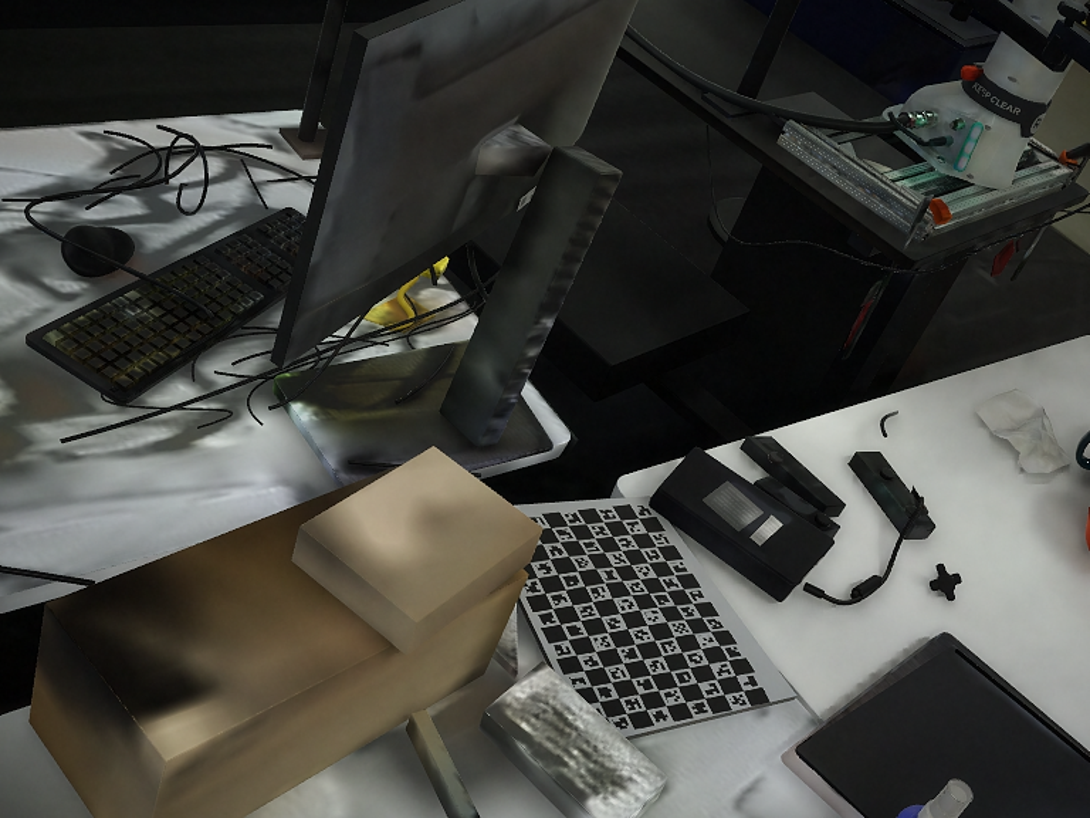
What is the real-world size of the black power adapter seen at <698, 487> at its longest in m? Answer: 0.19
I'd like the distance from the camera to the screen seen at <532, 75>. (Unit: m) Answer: 1.27
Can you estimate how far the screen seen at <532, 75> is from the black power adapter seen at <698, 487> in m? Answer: 0.50
